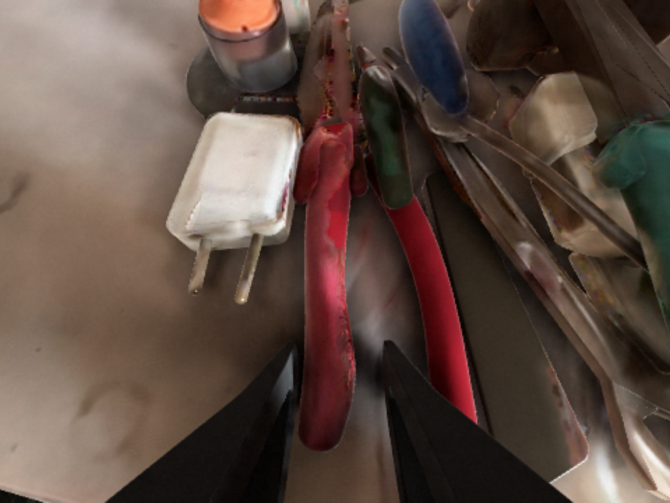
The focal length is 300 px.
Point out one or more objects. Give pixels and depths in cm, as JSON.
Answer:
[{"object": "metal spanners", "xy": [499, 213], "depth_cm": 11.7}, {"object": "red handled pliers", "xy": [341, 125], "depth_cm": 12.9}, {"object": "white adapter", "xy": [244, 189], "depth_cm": 11.6}, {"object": "blue handled screwdriver", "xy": [430, 41], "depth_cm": 13.2}, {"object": "dark green handle", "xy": [397, 176], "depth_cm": 11.5}]

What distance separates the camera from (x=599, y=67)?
98 millimetres

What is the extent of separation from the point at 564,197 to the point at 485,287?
4.0 cm

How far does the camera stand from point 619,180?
3.42 inches

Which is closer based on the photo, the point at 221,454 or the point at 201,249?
the point at 221,454

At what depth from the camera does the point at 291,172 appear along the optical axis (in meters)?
0.121

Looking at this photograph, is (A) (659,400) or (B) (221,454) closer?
(B) (221,454)

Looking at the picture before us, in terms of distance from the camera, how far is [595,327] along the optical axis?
102 millimetres

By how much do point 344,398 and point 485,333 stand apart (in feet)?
0.177

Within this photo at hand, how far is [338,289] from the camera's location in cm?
10.4

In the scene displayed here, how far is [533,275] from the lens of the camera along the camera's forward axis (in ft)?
0.343

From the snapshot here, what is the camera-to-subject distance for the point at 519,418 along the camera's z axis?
0.304 ft

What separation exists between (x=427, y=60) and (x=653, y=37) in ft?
0.425

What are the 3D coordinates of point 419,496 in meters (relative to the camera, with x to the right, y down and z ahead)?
(0.022, 0.063, 0.076)

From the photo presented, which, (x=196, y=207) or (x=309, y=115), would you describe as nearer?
(x=196, y=207)

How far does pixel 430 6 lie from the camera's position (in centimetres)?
14.8

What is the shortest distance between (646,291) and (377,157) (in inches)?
4.24

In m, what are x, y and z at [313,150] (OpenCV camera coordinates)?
(-0.009, -0.042, 0.123)
